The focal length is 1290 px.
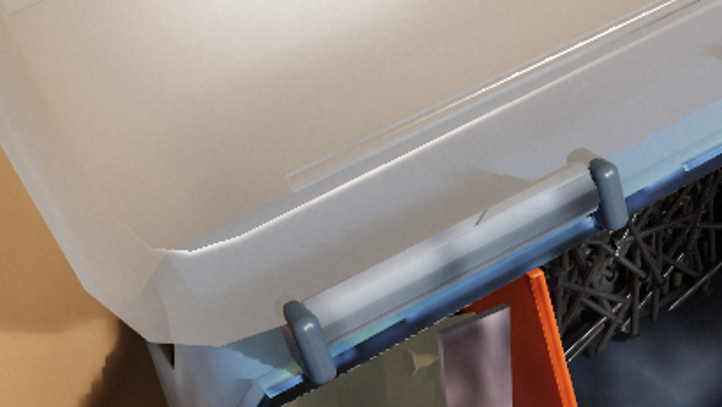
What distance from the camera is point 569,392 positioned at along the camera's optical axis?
20.1 centimetres

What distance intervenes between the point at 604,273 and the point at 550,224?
2.07 inches

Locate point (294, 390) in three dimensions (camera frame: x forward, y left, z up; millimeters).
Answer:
(179, 9, -26)

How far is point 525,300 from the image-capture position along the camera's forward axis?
7.72 inches

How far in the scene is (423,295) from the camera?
0.590 ft

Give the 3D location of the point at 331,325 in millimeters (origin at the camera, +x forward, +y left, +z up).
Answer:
(175, 4, -16)

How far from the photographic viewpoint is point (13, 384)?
0.223 m

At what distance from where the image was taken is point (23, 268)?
21.7cm

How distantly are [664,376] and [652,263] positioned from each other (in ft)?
0.067

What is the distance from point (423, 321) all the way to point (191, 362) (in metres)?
0.040

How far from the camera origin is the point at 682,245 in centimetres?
24.0

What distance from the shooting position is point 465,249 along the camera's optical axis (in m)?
0.180

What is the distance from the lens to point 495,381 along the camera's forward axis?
19.2cm

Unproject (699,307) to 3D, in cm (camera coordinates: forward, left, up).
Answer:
(24.2, -6.4, -2.0)

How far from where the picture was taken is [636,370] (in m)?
0.232
